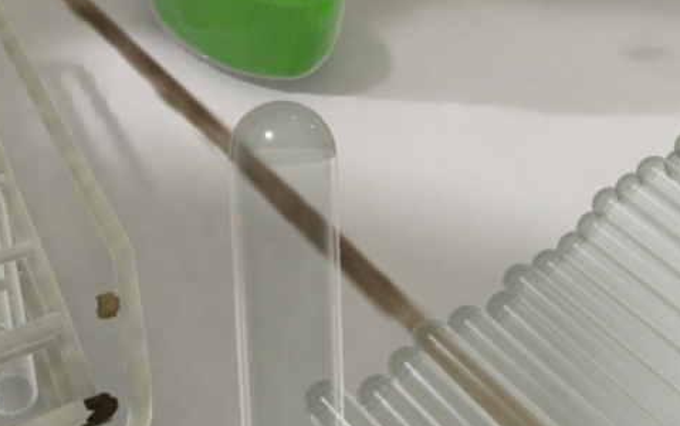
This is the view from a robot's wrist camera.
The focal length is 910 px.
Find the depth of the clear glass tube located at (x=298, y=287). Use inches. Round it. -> 4 inches
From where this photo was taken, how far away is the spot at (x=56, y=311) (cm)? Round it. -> 15 centimeters
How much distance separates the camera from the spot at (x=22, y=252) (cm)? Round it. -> 16 centimeters
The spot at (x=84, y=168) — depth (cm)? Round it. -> 17 centimeters
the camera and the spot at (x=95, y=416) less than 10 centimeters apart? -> no
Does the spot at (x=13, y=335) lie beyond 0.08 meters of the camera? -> yes
